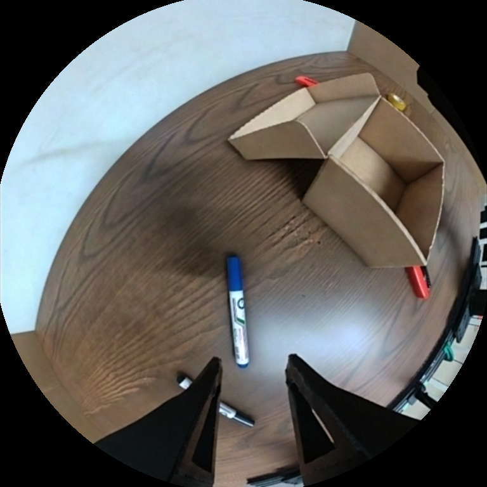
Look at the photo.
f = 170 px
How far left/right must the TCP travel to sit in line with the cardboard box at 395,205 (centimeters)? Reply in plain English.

In the left-right direction, the cardboard box at 395,205 is displaced from the claw by 23.8 cm right.

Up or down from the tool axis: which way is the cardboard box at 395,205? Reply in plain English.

In the gripper's frame, pointing straight at the cardboard box at 395,205 requires the gripper to move up.

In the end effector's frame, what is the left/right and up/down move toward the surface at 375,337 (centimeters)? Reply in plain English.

The in-plane displacement from the gripper axis to the surface at 375,337 amounts to 18.9 cm right and 8.9 cm down.

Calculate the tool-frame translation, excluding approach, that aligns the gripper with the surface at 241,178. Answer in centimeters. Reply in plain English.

Aligning the claw with the surface at 241,178 in gripper coordinates takes 0.8 cm left and 12.6 cm up.

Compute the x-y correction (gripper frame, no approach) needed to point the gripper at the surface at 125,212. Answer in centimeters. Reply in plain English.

The sideways and vertical offset from the gripper's axis to the surface at 125,212 is 19.5 cm left and 8.8 cm up.

